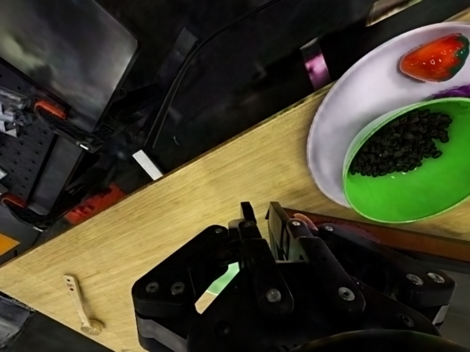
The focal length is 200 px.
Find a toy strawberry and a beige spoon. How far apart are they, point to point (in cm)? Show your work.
Toy strawberry: at (443, 59), depth: about 20.2 cm
Beige spoon: at (97, 328), depth: about 62.7 cm
Offset in the image plane: about 86.7 cm
Depth offset = 62.7 - 20.2 = 42.5 cm
Total distance = sqrt(offset in the image plane^2 + depth offset^2) = sqrt(86.7^2 + 42.5^2) = 96.6 cm
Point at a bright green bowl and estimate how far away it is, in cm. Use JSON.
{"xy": [442, 184], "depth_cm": 26.4}
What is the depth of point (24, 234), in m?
0.500
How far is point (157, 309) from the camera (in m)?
0.073
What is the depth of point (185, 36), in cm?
82.9
